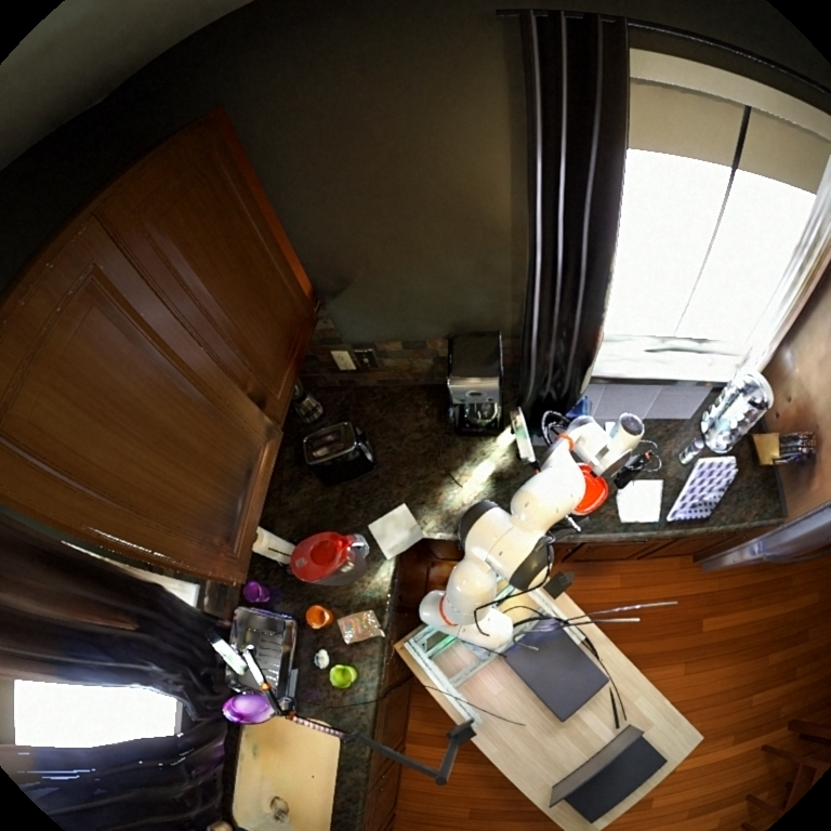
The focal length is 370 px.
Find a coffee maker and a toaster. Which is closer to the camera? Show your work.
Coffee maker: pixel (463, 372), depth ≈ 118.7 cm
Toaster: pixel (327, 449), depth ≈ 138.6 cm
Compare the depths: 118.7 < 138.6
Answer: coffee maker
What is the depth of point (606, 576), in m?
1.834
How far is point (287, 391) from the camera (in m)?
1.038
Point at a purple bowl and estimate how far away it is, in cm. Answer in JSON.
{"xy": [245, 703], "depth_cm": 87.0}
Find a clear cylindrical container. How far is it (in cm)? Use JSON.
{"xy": [734, 418], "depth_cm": 103.6}
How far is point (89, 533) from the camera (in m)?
0.414
